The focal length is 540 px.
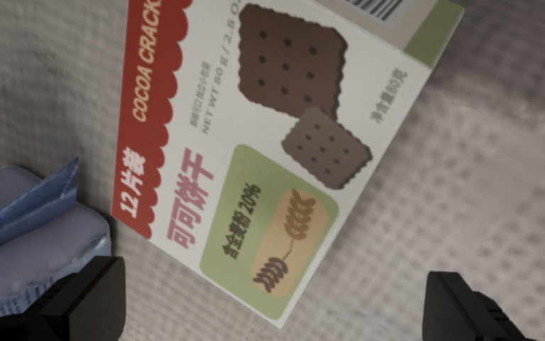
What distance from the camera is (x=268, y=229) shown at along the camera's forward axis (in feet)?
0.684

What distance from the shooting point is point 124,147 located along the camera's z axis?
22.5cm

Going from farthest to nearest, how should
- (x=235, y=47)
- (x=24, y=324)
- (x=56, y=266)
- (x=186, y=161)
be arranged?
(x=56, y=266) → (x=186, y=161) → (x=235, y=47) → (x=24, y=324)

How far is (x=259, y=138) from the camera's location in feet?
0.609

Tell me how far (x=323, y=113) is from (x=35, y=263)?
8.82 inches

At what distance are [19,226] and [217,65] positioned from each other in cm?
20.1

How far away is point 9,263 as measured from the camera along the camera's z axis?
12.18 inches

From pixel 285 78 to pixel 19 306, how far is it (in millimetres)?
234

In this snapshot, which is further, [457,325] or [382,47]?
[382,47]

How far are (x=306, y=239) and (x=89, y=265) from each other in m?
0.088

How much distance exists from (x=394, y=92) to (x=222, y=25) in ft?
0.187

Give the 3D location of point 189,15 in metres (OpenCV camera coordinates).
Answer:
(-0.026, -0.049, 0.172)

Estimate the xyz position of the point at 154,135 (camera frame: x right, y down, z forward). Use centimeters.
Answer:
(-4.6, -1.4, 21.1)

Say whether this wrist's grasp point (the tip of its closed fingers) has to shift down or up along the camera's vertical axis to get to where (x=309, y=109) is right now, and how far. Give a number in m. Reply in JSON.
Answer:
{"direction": "up", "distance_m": 0.052}

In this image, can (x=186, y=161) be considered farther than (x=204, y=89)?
Yes

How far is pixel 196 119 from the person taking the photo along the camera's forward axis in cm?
19.5

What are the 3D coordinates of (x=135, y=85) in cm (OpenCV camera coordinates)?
(-5.1, -3.1, 20.1)

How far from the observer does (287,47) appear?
0.528 feet

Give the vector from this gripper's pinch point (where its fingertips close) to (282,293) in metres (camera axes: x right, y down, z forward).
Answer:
(0.004, 0.018, 0.075)

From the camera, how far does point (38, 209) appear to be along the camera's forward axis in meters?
0.320

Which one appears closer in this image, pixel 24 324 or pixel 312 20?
pixel 24 324

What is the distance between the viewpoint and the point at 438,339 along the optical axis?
0.433ft

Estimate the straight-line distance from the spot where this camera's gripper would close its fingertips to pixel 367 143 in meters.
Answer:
0.052

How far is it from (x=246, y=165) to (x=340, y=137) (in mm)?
41

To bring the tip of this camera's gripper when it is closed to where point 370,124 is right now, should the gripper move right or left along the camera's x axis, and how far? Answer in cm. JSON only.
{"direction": "right", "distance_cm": 2.8}

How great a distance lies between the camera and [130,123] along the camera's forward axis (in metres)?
0.214

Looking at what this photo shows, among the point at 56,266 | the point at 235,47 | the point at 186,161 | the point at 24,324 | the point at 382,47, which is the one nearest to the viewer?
the point at 24,324
